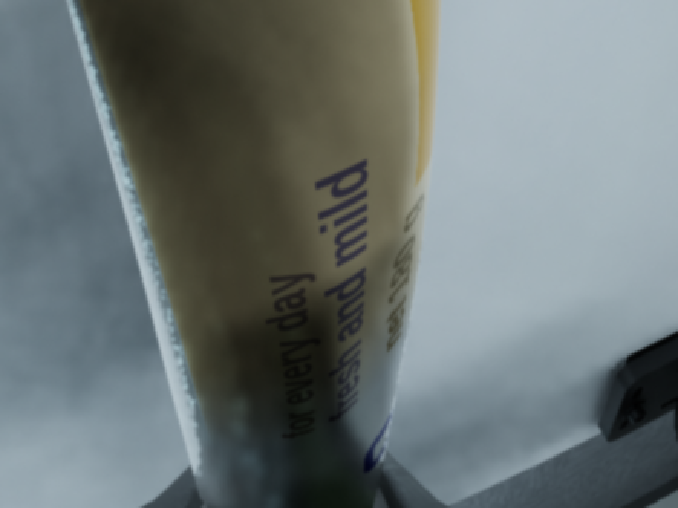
How far is the surface at x=274, y=32 from the surface at x=156, y=77?
8 mm
How far is the surface at x=612, y=438 from the surface at x=389, y=110?
346 mm
How far is the surface at x=319, y=196 from the surface at x=297, y=72?
11 mm
What's the depth of the surface at x=297, y=72 in this frame?
41 mm
the depth at the surface at x=612, y=438?
338 mm
How much distance separates the camera from the surface at x=387, y=106?
49 mm
depth of the surface at x=389, y=110
49 mm
Along the viewing direction, how far away is the surface at x=274, y=32?
38 mm
